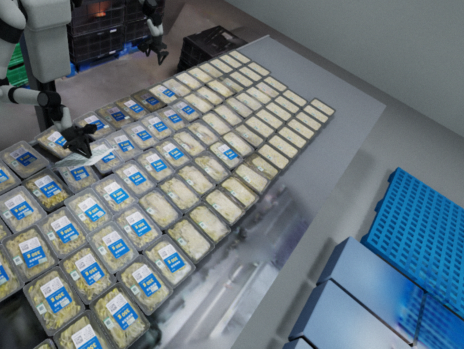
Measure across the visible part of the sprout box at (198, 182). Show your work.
Actual size ≈ 18.3 cm
Edges: (181, 166), (208, 191)
Size in the image = √((208 − 181)² + (191 − 166)²) = 37 px
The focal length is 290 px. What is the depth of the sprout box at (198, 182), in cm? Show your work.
Distance from the camera = focal length × actual size / size in the image = 290 × 18.3 / 37 = 143.4 cm
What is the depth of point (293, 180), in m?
1.58
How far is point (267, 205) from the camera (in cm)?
142.7
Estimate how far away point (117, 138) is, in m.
1.42
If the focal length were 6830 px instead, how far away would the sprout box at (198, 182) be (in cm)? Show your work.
Distance from the camera = focal length × actual size / size in the image = 6830 × 18.3 / 37 = 3378.1 cm
